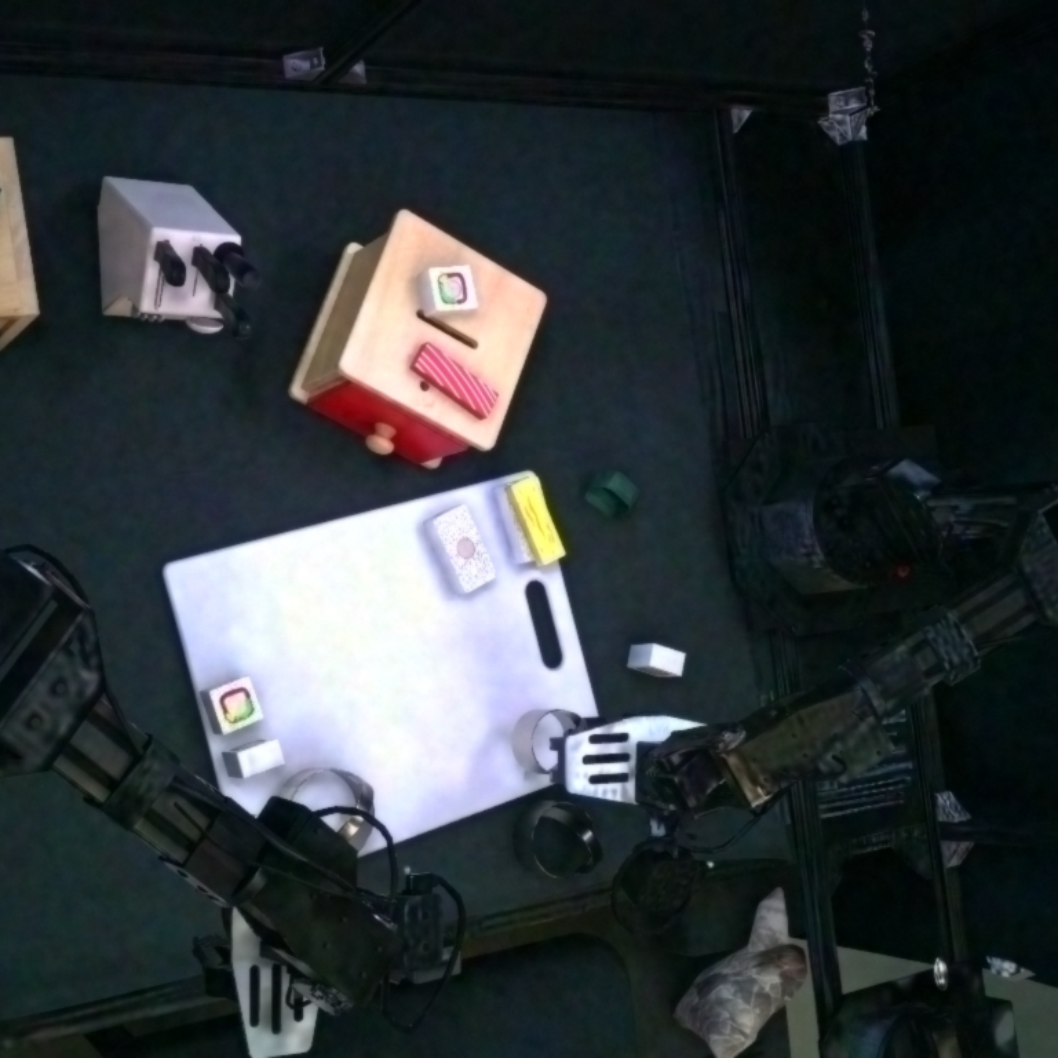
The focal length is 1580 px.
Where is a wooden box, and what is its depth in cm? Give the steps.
Pixel: (420, 427)
Edges: (377, 453), (461, 242)
Span in the image = sqrt((461 - 377)^2 + (453 - 242)^2) = 227 px
Real span ≈ 18.5 cm
Depth = focal length * real span / span in the image = 1580 * 18.5 / 227 = 128.8 cm
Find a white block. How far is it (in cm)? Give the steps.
Pixel: (478, 568)
Edges: (442, 511), (477, 588)
Span in the image = sqrt((477 - 442)^2 + (588 - 511)^2) = 85 px
Real span ≈ 7.2 cm
Depth = focal length * real span / span in the image = 1580 * 7.2 / 85 = 133.8 cm
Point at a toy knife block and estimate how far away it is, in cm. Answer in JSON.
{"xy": [132, 245], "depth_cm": 117.6}
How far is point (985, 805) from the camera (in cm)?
159.1
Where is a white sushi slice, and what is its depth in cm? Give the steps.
Pixel: (223, 710)
Edges: (207, 714), (256, 695)
Span in the image = sqrt((256 - 207)^2 + (714 - 695)^2) = 53 px
Real span ≈ 4.1 cm
Depth = focal length * real span / span in the image = 1580 * 4.1 / 53 = 122.2 cm
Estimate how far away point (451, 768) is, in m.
1.350
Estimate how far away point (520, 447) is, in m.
1.425
